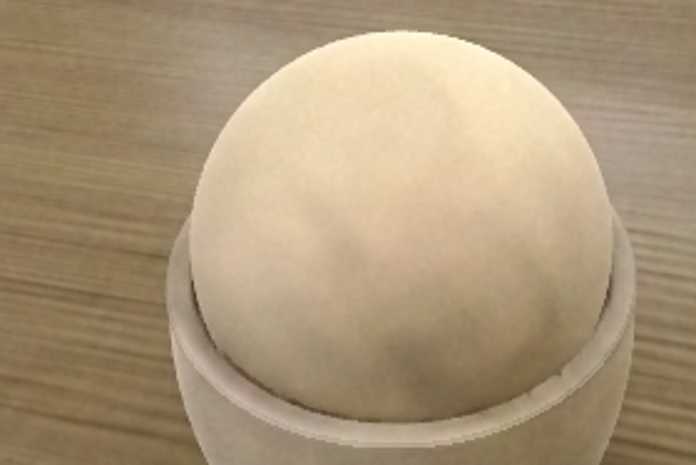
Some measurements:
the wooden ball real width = 37 mm.
